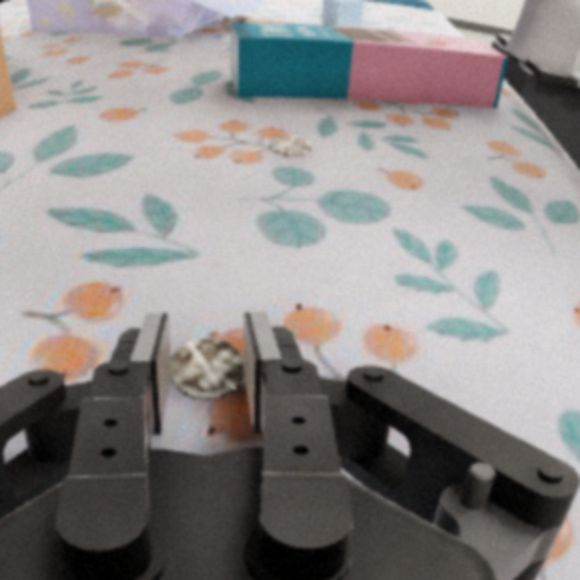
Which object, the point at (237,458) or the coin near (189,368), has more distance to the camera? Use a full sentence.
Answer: Ranking the point at (237,458) and the coin near (189,368) by depth, the farther comes out as the coin near (189,368).
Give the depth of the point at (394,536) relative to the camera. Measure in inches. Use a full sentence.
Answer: The point at (394,536) lies at roughly 2.7 in from the camera.
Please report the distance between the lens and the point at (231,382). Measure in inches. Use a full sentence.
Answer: The point at (231,382) lies at roughly 6.3 in from the camera.
